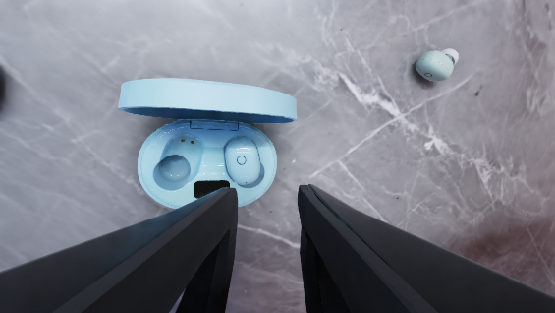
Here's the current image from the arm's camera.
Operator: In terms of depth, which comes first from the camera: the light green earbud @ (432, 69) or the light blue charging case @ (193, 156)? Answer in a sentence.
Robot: I'd say the light blue charging case.
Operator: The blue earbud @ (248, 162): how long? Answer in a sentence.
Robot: It measures roughly 21 millimetres.
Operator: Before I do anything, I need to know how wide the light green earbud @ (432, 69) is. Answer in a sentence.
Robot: My estimate is 19 millimetres.
